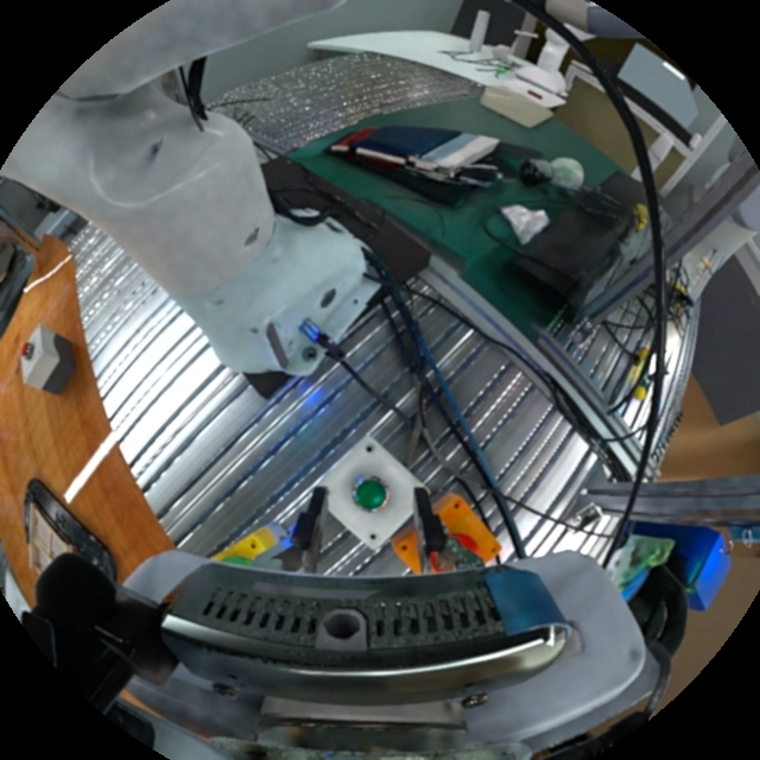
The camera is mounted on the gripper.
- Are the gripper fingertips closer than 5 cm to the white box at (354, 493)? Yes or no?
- Yes.
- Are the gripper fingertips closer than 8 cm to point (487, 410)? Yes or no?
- No.
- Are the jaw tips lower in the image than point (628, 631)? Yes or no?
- No.
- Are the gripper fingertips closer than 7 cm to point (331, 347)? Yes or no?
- No.
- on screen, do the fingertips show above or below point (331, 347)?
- Below.
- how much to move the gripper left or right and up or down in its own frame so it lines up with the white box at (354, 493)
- 1.2 cm left; 1.1 cm down.
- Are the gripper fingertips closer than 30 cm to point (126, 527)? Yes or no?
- No.
